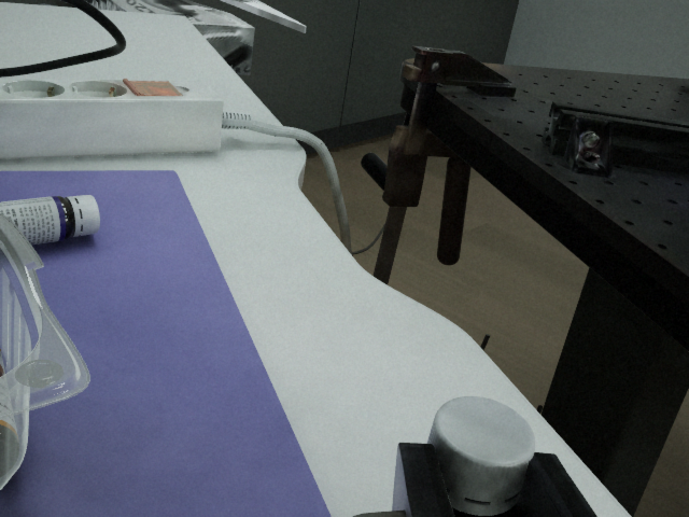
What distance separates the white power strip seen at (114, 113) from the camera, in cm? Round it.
about 53 centimetres
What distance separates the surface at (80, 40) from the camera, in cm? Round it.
about 81 centimetres
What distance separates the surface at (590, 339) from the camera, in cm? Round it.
about 59 centimetres
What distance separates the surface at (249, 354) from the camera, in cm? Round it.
about 35 centimetres
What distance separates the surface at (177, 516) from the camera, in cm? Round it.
about 26 centimetres
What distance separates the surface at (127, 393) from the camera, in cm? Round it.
about 32 centimetres
